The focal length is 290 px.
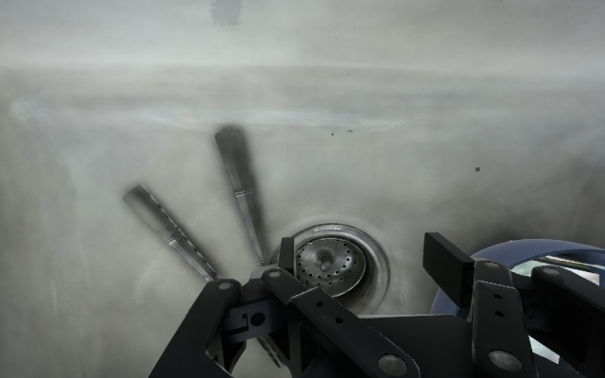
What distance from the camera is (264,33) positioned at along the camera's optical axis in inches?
5.05

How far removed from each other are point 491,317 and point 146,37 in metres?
0.173

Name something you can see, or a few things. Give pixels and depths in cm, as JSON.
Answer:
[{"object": "fork", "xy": [232, 162], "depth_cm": 22.9}]

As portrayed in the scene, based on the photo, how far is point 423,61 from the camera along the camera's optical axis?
165mm

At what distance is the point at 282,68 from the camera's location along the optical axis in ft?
0.605

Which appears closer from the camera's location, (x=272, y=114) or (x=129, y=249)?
(x=272, y=114)

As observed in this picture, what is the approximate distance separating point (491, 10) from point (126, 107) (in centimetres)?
23.2

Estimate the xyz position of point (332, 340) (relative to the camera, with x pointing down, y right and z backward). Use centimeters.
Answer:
(3.8, 0.8, -7.2)

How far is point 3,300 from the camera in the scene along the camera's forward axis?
21.8 centimetres

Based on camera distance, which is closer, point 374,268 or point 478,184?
point 478,184

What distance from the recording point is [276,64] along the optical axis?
17.8 cm

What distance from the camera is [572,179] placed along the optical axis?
241mm

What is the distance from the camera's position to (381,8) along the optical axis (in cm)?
10.3

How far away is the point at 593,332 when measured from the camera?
0.291 feet

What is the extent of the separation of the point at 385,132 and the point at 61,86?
24.0 cm

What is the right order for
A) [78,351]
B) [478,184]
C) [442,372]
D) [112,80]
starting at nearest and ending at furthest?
[442,372] < [112,80] < [478,184] < [78,351]

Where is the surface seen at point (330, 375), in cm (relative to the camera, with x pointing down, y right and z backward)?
(4.5, 0.7, -7.0)

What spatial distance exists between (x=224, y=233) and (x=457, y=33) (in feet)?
0.707
